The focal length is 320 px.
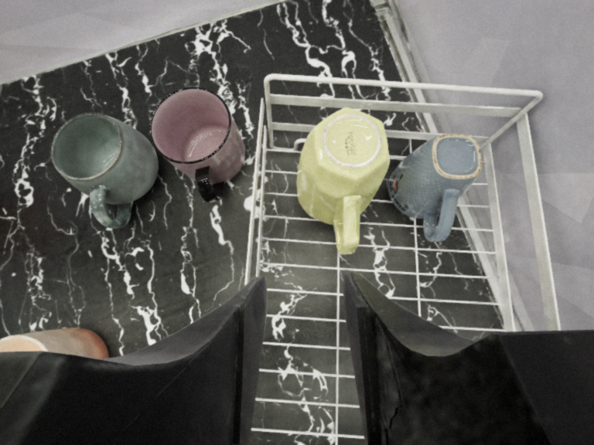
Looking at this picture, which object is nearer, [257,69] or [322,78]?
[322,78]

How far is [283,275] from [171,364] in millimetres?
331

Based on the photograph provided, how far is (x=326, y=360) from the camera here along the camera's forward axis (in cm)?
36.6

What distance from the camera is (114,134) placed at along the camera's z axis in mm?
412

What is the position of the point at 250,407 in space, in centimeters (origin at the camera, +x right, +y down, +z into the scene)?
(-1.7, 6.6, 11.4)

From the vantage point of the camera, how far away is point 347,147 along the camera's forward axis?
0.253m

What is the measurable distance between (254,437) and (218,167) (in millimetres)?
304

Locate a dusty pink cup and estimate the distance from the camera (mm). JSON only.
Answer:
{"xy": [211, 138], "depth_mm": 424}

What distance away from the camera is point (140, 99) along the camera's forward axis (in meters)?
0.453

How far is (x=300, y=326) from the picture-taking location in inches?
14.79

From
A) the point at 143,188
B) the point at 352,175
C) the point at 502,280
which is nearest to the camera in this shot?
the point at 352,175

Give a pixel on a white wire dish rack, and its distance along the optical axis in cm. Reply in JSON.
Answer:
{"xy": [545, 277], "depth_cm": 28.0}

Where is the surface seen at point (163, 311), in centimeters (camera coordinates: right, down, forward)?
(-16.2, 10.9, 39.0)

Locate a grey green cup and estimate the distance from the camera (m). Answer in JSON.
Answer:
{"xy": [92, 147], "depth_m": 0.407}

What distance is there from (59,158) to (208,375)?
38.4 cm

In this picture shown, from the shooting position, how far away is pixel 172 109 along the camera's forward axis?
367 mm

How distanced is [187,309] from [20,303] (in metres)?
0.216

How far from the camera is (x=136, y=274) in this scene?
0.401 m

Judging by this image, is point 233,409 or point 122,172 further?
point 122,172

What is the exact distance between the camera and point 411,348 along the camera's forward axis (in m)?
0.065

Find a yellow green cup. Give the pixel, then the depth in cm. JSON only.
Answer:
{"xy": [353, 162], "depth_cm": 24.8}
